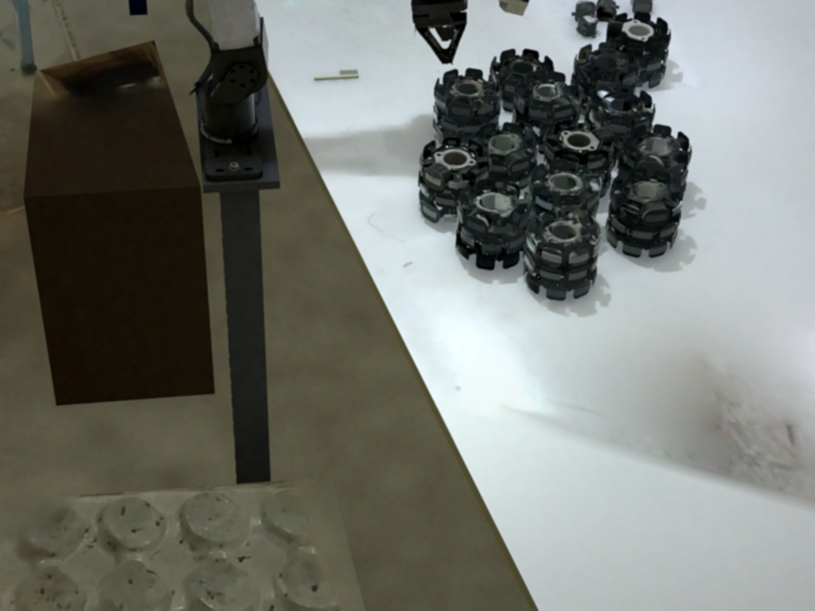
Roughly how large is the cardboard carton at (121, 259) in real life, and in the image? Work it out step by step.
Physical span ≈ 58.6 cm
Edges: (90, 56), (144, 399)
Span in the image = sqrt((144 - 90)^2 + (399 - 56)^2) = 347 px
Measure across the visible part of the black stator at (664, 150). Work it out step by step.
Physical span ≈ 8.6 cm
Edges: (620, 150), (692, 150)
Span in the image = 692 - 620 = 72 px
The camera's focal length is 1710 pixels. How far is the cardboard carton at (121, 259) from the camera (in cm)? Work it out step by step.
Distance = focal length * physical span / span in the image = 1710 * 58.6 / 347 = 288.8 cm
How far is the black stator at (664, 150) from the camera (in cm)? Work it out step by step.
Distance = focal length * physical span / span in the image = 1710 * 8.6 / 72 = 204.2 cm
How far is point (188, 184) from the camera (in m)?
2.643
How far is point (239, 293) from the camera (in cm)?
231.8
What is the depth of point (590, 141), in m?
2.078
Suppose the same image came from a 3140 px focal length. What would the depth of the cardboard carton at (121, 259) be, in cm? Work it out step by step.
Distance = focal length * physical span / span in the image = 3140 * 58.6 / 347 = 530.3 cm
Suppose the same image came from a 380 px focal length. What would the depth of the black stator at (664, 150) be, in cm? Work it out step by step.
Distance = focal length * physical span / span in the image = 380 * 8.6 / 72 = 45.4 cm
